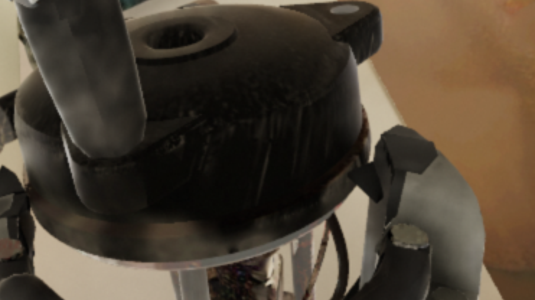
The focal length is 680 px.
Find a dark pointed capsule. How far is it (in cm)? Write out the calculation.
Pixel: (74, 5)
Opposite edges: (32, 50), (123, 14)
Size in pixels = sqrt((123 - 32)^2 + (50 - 14)^2) = 98 px
Actual size: about 1.7 cm
Depth = focal length * actual size / size in pixels = 680 * 1.7 / 98 = 11.8 cm
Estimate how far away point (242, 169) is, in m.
0.146
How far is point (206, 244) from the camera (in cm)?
14.9
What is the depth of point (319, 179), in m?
0.160
